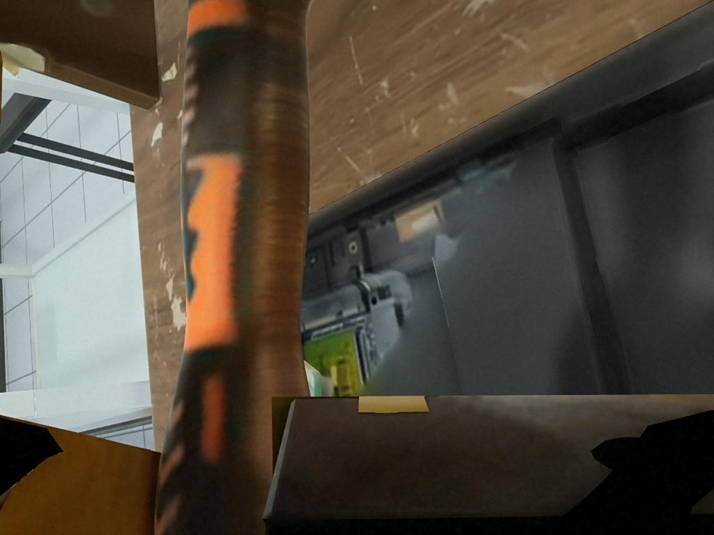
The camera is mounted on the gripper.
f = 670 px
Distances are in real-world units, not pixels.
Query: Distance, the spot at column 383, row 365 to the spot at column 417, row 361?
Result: around 1.3 centimetres
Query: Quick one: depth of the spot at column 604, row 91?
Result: around 13.5 centimetres
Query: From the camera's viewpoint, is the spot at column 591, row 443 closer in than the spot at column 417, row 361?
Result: yep
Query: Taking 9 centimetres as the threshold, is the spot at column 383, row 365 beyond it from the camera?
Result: yep
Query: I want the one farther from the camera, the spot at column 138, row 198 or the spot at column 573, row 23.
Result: the spot at column 138, row 198
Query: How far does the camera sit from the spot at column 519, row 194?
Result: around 15.2 centimetres
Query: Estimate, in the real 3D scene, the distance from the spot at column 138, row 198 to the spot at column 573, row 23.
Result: around 24.8 centimetres
